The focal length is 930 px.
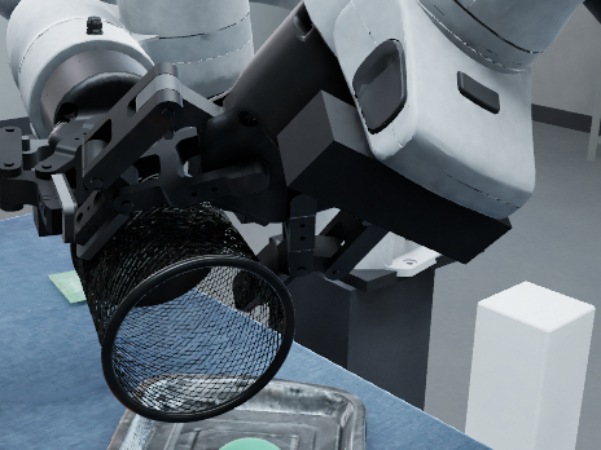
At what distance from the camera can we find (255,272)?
0.401 meters

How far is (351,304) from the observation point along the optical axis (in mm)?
1023

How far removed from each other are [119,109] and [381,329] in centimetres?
72.4

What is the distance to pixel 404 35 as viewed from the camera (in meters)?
0.309

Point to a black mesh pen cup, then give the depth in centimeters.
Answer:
[175, 268], 38.5 centimeters

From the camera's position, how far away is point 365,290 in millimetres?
1011

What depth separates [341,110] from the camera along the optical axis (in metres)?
0.317

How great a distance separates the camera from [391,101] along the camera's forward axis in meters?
0.304

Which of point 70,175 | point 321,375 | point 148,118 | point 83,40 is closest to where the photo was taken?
point 148,118

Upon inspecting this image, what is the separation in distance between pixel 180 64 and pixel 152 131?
30.0 cm

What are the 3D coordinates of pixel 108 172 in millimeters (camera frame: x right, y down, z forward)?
(-80, -22, 387)

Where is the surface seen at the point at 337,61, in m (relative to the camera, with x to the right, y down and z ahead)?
(0.014, -0.061, 0.345)

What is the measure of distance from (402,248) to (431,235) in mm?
716

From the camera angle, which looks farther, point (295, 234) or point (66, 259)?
point (66, 259)

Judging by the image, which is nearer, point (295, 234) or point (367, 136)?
point (367, 136)

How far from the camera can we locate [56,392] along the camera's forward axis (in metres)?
0.795

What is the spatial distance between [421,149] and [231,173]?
11.6 cm

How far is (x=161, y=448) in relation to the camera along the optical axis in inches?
28.19
